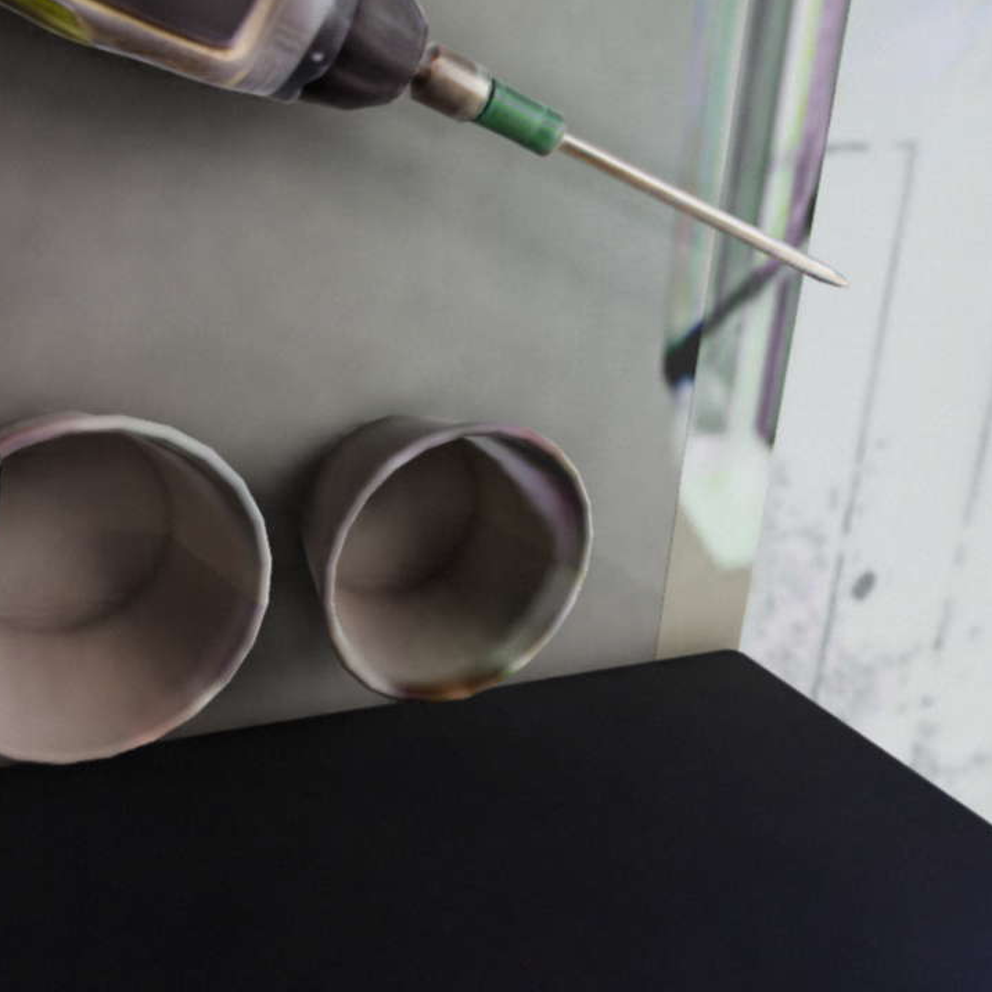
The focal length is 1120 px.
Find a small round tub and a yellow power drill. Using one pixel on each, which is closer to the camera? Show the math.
Small round tub: at (457, 597), depth ≈ 34.6 cm
Yellow power drill: at (244, 7), depth ≈ 23.0 cm
Comparison: 23.0 < 34.6
Closer to the camera: yellow power drill
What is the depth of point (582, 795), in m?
0.33
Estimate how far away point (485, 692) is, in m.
0.38
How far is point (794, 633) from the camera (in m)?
1.95
